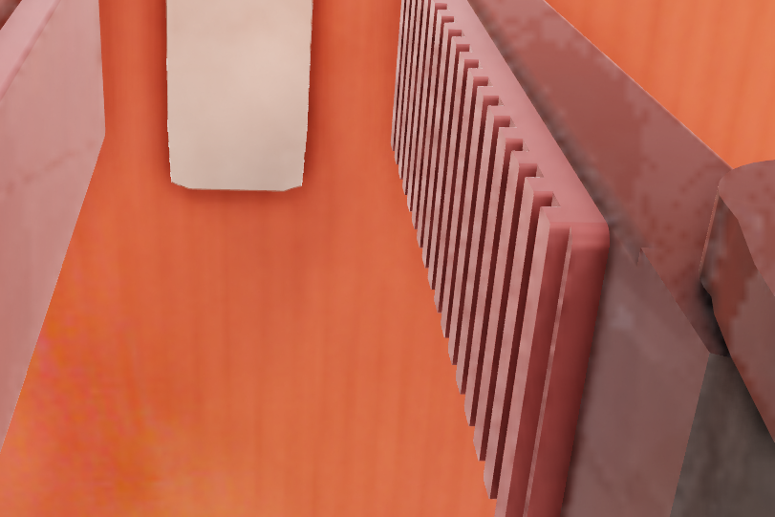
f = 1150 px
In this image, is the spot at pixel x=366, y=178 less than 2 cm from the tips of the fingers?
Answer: No.
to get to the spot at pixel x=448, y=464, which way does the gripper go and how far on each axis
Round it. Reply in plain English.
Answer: 3 cm right, 7 cm down and 2 cm forward to reach the spot at pixel x=448, y=464.
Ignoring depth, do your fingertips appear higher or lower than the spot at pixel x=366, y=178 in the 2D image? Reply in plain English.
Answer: The fingertips are higher in the 2D image.
